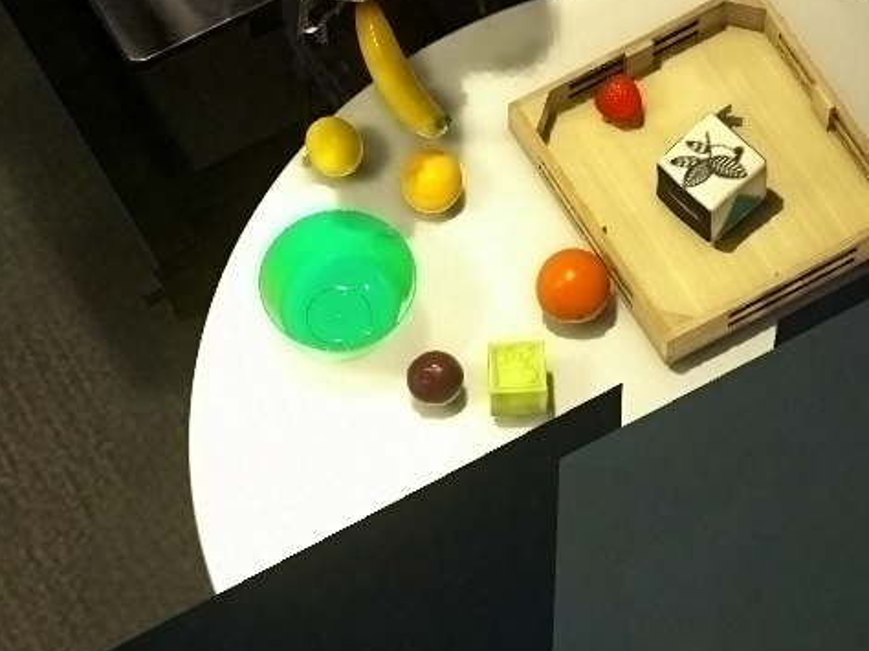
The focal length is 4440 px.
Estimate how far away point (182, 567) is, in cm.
498.6
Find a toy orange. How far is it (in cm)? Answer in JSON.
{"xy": [578, 274], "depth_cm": 422.6}
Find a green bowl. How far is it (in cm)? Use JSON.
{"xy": [345, 305], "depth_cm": 429.4}
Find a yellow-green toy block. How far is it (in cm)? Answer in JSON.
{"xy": [519, 371], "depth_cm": 420.2}
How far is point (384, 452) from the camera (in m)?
4.228
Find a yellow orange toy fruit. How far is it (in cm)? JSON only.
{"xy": [435, 193], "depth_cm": 429.7}
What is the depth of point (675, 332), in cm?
421.2
